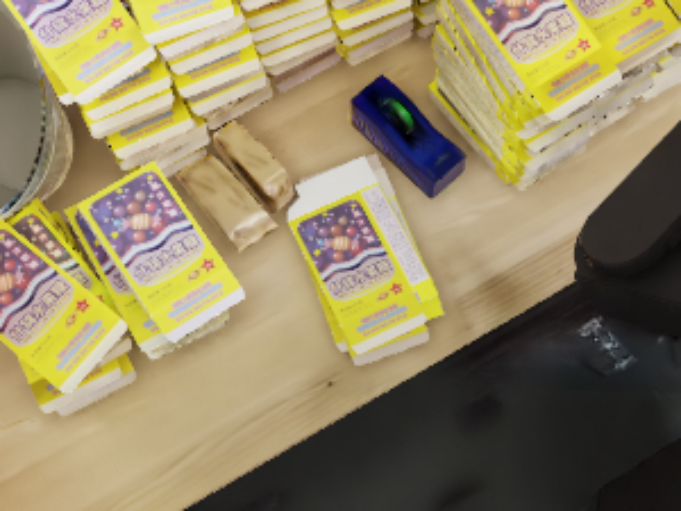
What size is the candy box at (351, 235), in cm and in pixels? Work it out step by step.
True size: about 23.1 cm
Opposite edges: (320, 175), (402, 333)
Size in pixels = sqrt((402 - 320)^2 + (333 - 175)^2) = 178 px
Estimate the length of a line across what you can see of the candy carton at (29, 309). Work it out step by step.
True size: about 9.7 cm
Opposite edges: (2, 342), (63, 270)
Size in pixels = sqrt((63 - 2)^2 + (342 - 270)^2) = 94 px
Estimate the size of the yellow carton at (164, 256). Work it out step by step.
True size: about 18.9 cm
Opposite edges: (115, 183), (207, 320)
Size in pixels = sqrt((207 - 115)^2 + (320 - 183)^2) = 165 px
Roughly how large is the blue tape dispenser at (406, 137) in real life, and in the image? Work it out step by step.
True size: about 16.5 cm
Opposite edges: (359, 91), (451, 182)
Size in pixels = sqrt((451 - 359)^2 + (182 - 91)^2) = 129 px
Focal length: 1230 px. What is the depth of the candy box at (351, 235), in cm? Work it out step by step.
Depth = focal length * true size / size in pixels = 1230 * 23.1 / 178 = 159.6 cm
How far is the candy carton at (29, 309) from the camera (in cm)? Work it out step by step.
Depth = focal length * true size / size in pixels = 1230 * 9.7 / 94 = 126.9 cm
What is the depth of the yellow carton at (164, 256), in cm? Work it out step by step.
Depth = focal length * true size / size in pixels = 1230 * 18.9 / 165 = 140.9 cm
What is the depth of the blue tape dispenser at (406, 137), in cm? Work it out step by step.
Depth = focal length * true size / size in pixels = 1230 * 16.5 / 129 = 157.3 cm
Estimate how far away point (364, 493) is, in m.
2.113
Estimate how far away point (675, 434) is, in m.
2.168
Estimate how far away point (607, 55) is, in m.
1.321
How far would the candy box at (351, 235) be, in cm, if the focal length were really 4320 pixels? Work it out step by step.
Depth = focal length * true size / size in pixels = 4320 * 23.1 / 178 = 560.6 cm
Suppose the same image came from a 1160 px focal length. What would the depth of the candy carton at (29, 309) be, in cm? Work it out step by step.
Depth = focal length * true size / size in pixels = 1160 * 9.7 / 94 = 119.7 cm
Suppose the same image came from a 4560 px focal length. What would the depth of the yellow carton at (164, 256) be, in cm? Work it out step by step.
Depth = focal length * true size / size in pixels = 4560 * 18.9 / 165 = 522.3 cm
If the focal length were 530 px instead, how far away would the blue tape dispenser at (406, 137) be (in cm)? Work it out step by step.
Depth = focal length * true size / size in pixels = 530 * 16.5 / 129 = 67.8 cm
